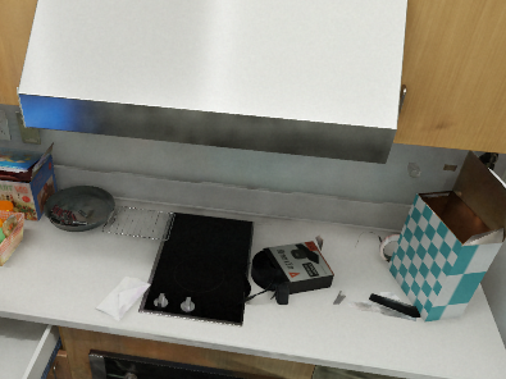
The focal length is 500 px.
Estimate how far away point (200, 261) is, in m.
1.608
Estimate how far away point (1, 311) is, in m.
1.449
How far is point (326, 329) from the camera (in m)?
1.418
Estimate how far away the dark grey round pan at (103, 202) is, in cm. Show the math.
Real size ≈ 24.3 cm
Edges: (43, 208), (113, 208)
Size in pixels = 113 - 43 = 70 px
Distance = focal length × real size / size in pixels = 500 × 24.3 / 70 = 173.6 cm
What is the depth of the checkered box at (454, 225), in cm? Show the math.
Real size ≈ 42.6 cm
Edges: (411, 302), (488, 167)
Size in pixels = √((488 - 411)² + (302 - 167)²) = 155 px
Distance = focal length × real size / size in pixels = 500 × 42.6 / 155 = 137.4 cm
